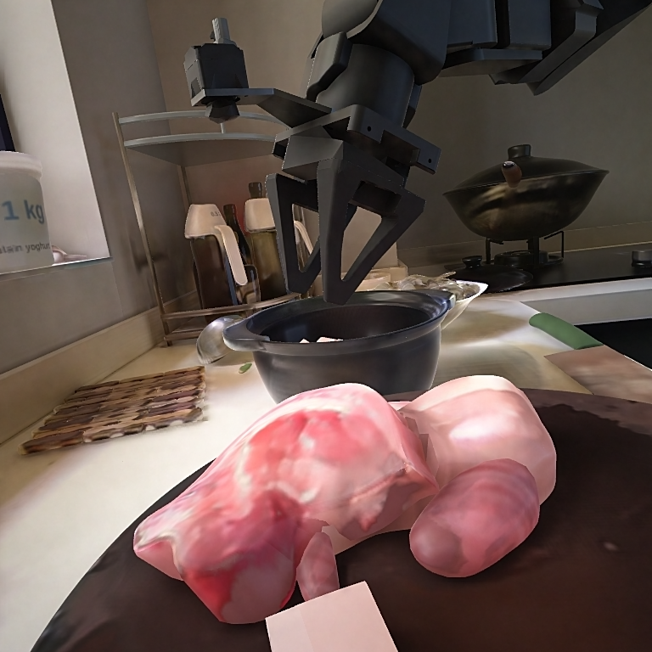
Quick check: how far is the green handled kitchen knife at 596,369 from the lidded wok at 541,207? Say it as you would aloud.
Fifty-nine centimetres
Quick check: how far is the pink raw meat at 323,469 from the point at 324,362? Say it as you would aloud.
Fifteen centimetres
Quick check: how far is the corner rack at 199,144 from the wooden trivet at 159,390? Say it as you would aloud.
Forty centimetres
